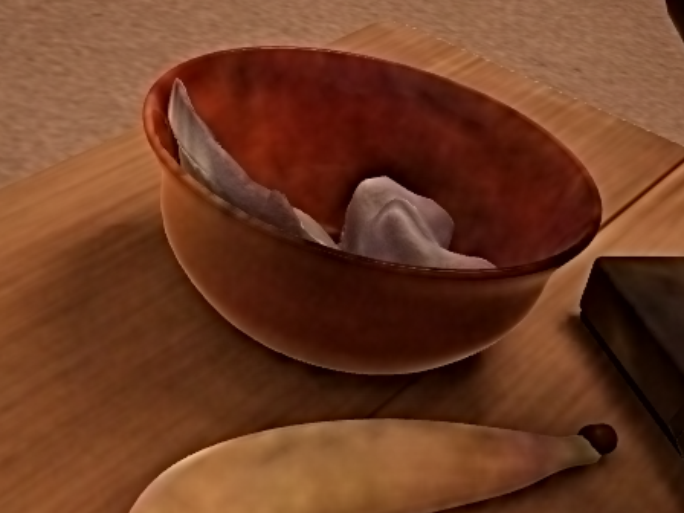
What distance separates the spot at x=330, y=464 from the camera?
About 0.449 m

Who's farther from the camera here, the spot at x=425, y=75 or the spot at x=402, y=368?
The spot at x=425, y=75

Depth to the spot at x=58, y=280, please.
About 0.540 m

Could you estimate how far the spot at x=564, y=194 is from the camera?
About 0.553 m

